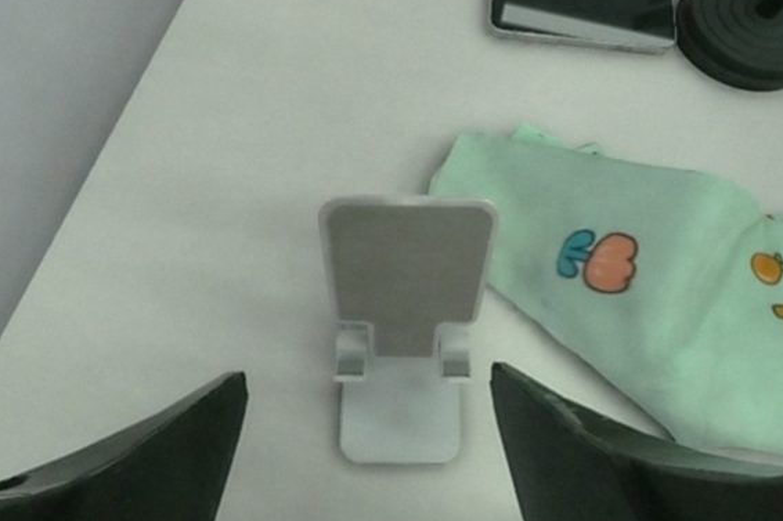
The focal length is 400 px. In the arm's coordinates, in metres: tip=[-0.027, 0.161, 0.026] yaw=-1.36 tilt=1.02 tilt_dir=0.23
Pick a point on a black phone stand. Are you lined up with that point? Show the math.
Black phone stand: pixel (761, 15)
Spot straight below the gripper: (378, 370)
Offset right in the picture ≈ 0.292 m
Offset up in the picture ≈ 0.245 m
Picture right, in the arm's axes = (cos(yaw), sin(yaw)) = (cos(-1.36), sin(-1.36)) = (0.209, -0.978)
Picture up, in the arm's axes = (-sin(yaw), cos(yaw)) = (0.978, 0.209)
Move = offset right × picture right + offset up × picture up = 0.292 × (0.209, -0.978) + 0.245 × (0.978, 0.209) = (0.301, -0.234) m
New position = tip + move = (-0.027, 0.161) + (0.301, -0.234) = (0.274, -0.073) m
Length of the move = √(0.301² + (-0.234)²) = 0.381 m
Lined up (within 0.02 m)? 0.381 ≥ 0.02, so no
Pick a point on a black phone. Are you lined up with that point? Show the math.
Black phone: pixel (538, 2)
Spot straight below the gripper: (378, 370)
Offset right in the picture ≈ 0.133 m
Offset up in the picture ≈ 0.277 m
Picture right, in the arm's axes = (cos(yaw), sin(yaw)) = (cos(-1.36), sin(-1.36)) = (0.209, -0.978)
Picture up, in the arm's axes = (-sin(yaw), cos(yaw)) = (0.978, 0.209)
Move = offset right × picture right + offset up × picture up = 0.133 × (0.209, -0.978) + 0.277 × (0.978, 0.209) = (0.299, -0.072) m
New position = tip + move = (-0.027, 0.161) + (0.299, -0.072) = (0.272, 0.089) m
Length of the move = √(0.299² + (-0.072)²) = 0.308 m
Lined up (within 0.02 m)? 0.308 ≥ 0.02, so no
